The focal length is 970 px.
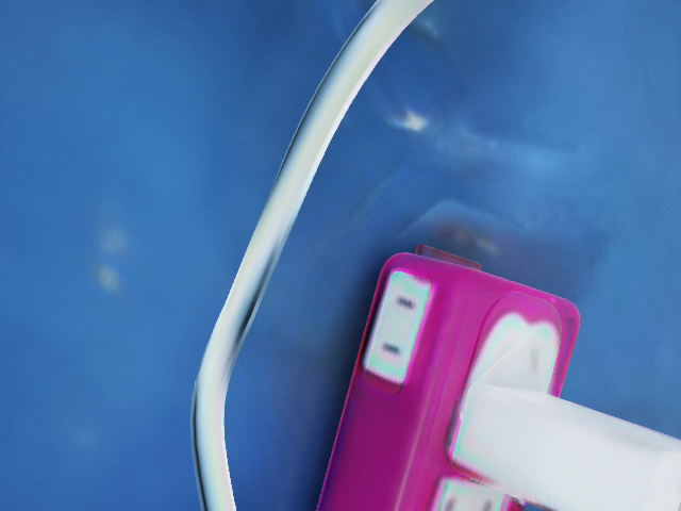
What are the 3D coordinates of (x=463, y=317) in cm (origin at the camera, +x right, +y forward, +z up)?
(3.1, 24.7, -1.6)

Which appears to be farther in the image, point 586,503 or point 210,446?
point 586,503

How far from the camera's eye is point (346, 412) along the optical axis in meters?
0.263

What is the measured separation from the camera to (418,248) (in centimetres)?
27.8

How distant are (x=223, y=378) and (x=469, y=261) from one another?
137mm

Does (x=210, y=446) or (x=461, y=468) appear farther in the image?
(x=461, y=468)

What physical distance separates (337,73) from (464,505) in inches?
6.00

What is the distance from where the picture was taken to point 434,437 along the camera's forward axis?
24.9 cm

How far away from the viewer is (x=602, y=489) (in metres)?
0.220

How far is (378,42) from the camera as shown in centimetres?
14.5

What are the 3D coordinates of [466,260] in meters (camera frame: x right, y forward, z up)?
(0.038, 0.291, -0.001)

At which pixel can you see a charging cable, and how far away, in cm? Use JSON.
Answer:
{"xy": [344, 77], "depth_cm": 14.9}

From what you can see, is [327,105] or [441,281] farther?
[441,281]

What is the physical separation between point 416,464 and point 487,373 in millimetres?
31

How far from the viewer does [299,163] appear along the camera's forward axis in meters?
0.158

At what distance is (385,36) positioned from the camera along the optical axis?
0.145 metres

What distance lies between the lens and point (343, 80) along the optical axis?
0.488 ft

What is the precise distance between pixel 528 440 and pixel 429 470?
29mm
